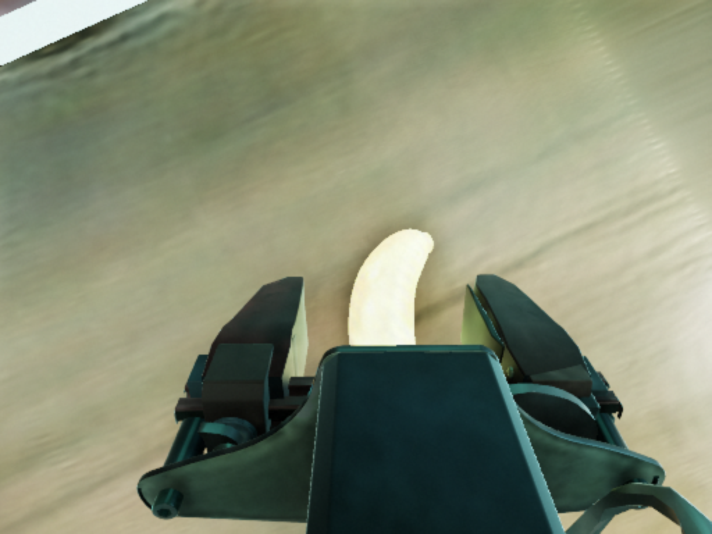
Input: Should the hand be moved left or right to match up with the spot at 655,47? Return JSON.
Output: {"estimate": "right"}
Input: Which way is the spot at 41,266 from the fingertips, left or right, and how far (cm)? Return JSON. Positive means right.
Output: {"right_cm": -13.1}
Input: Distance from the jaw tips to the spot at 41,266 along the approach axis (cm)? Return JSON.
Output: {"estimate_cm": 3.7}
Input: Report the distance the spot at 655,47 lies ahead of the fingertips along the gripper's heading. Answer in cm. Return JSON.
Output: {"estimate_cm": 8.0}
Input: My hand camera: how far up or down to the spot at 374,238 from my aim (cm)? Return JSON. Count down as positive.
Output: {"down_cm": -0.3}
Input: find the forward offset of the spot at 374,238 from the fingertips along the gripper's pointing direction
Answer in cm. Return JSON.
Output: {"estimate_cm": 4.3}
